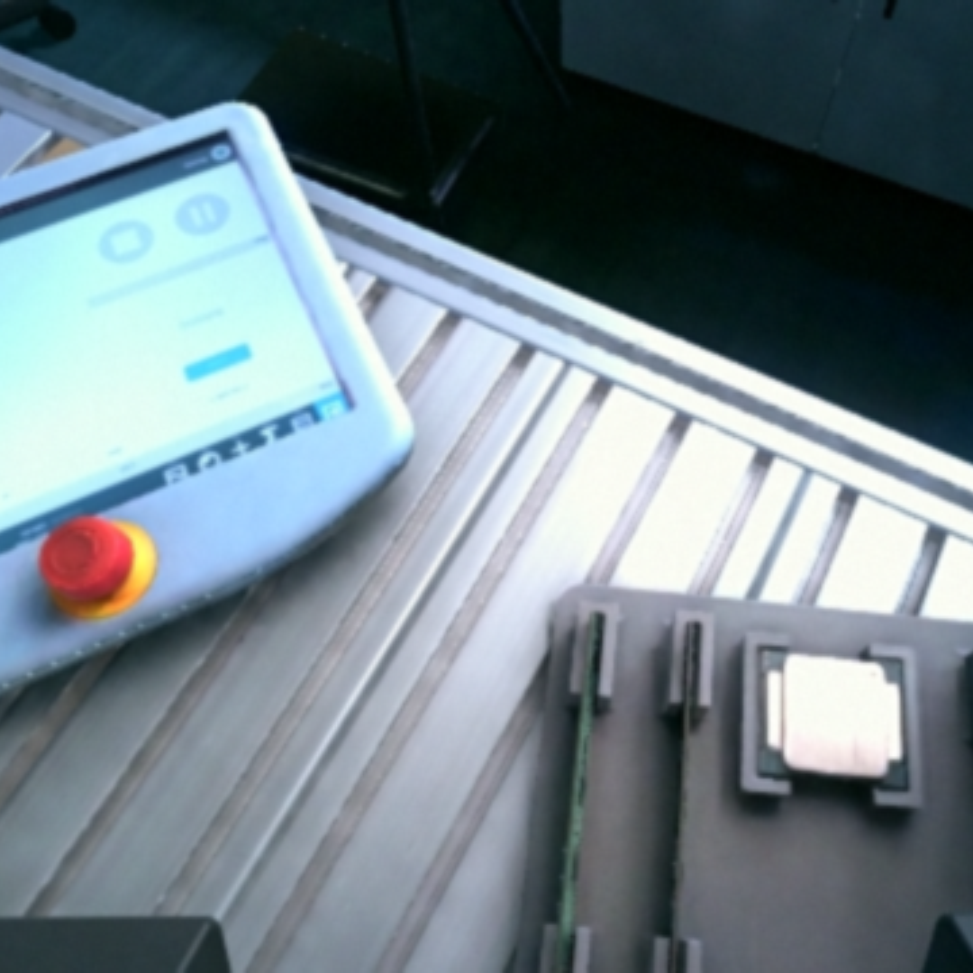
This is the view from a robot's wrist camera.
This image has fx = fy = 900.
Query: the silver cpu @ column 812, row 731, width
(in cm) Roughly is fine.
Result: 5
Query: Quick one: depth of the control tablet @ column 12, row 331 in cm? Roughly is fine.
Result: 38
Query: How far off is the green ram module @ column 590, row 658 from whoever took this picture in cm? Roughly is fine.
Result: 33
